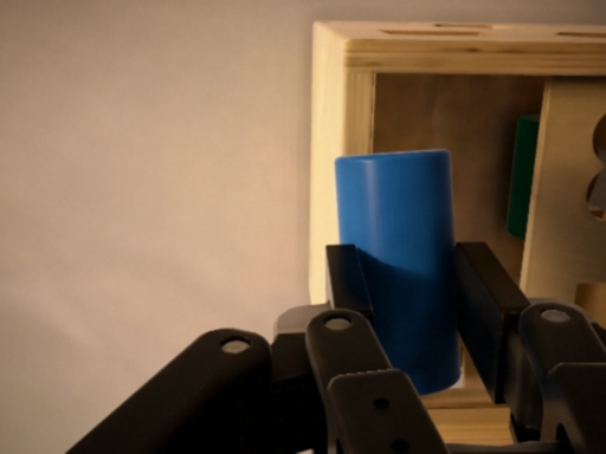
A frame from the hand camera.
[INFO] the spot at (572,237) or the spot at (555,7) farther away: spot at (555,7)
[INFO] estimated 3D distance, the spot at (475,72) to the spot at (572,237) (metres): 0.071
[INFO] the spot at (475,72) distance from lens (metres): 0.203
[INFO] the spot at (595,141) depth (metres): 0.321
